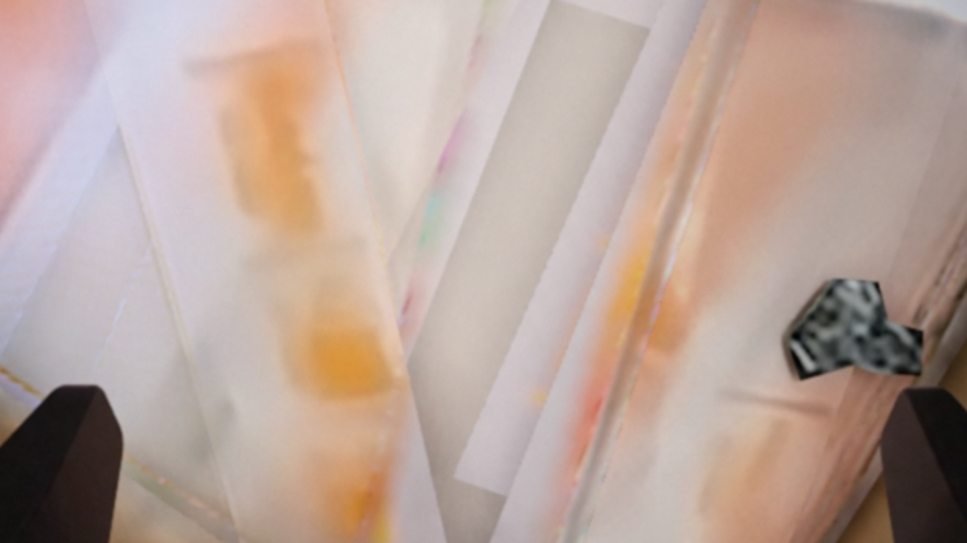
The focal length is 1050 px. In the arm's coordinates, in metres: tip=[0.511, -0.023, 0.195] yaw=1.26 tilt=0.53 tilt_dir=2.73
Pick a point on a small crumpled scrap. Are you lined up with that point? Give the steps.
Small crumpled scrap: pixel (847, 321)
Where the gripper would land: (472, 177)
Gap right in the picture ~ 0.077 m
Gap up in the picture ~ -0.029 m
Picture right, in the arm's axes = (cos(yaw), sin(yaw)) = (cos(1.26), sin(1.26)) = (0.306, 0.952)
Picture up, in the arm's axes = (-sin(yaw), cos(yaw)) = (-0.952, 0.306)
Move = gap right * picture right + gap up * picture up = 0.077 * (0.306, 0.952) + (-0.029) * (-0.952, 0.306) = (0.051, 0.064) m
Target = tip + move = (0.511, -0.023) + (0.051, 0.064) = (0.562, 0.041) m
Distance to move = sqrt(0.051**2 + 0.064**2) = 0.082 m
Lined up (within 0.02 m)? 0.082 >= 0.02, so no
